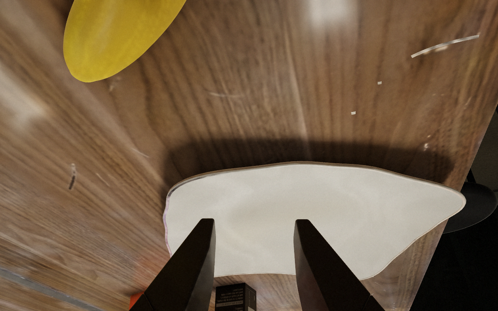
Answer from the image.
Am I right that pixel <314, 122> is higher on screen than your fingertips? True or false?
True.
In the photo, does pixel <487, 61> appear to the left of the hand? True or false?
False.
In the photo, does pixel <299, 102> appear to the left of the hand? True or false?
False.
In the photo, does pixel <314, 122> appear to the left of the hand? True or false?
False.
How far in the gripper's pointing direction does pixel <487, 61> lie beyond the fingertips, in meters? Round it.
0.10 meters forward.
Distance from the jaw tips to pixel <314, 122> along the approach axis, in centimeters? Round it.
About 11 centimeters.
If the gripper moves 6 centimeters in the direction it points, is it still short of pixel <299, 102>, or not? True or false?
True.
